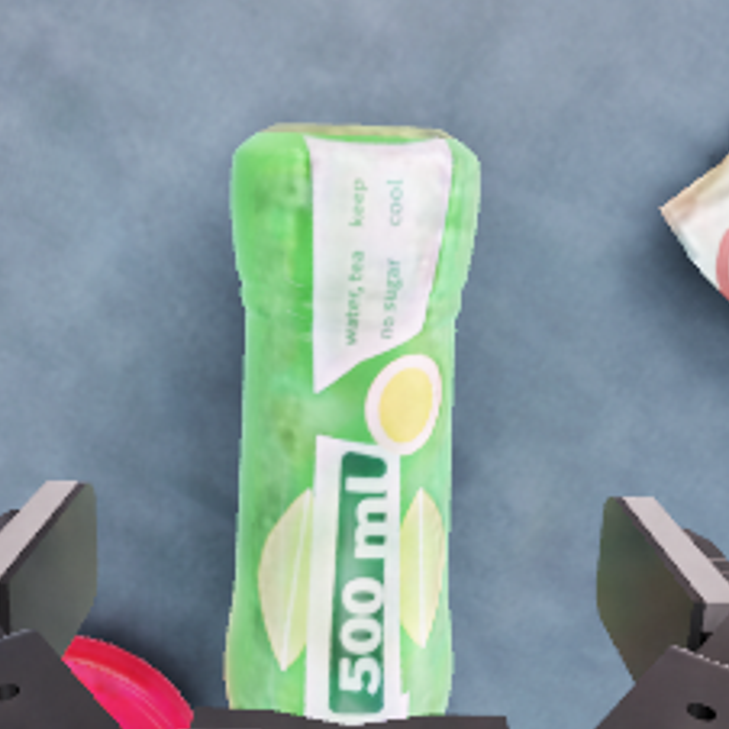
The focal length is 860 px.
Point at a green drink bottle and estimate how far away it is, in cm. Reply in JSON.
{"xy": [327, 495], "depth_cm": 20.9}
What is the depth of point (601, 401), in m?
0.266
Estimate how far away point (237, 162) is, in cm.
20.6
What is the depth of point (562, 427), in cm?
26.8
